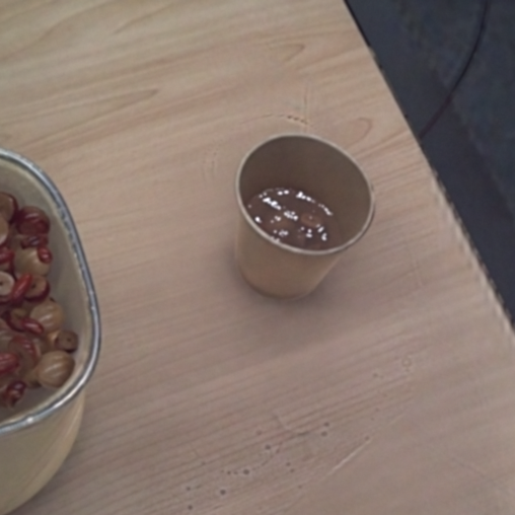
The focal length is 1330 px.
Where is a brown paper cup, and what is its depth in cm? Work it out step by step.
Location: (323, 195)
Edges: (238, 164), (339, 257)
Apparent span = sqrt((339 - 238)**2 + (257 - 164)**2) = 137 px
Actual span ~ 7.1 cm
Depth = focal length * actual span / apparent span = 1330 * 7.1 / 137 = 68.9 cm
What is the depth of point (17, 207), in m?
0.617
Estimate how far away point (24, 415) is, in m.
0.574
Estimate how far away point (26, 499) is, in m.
0.682
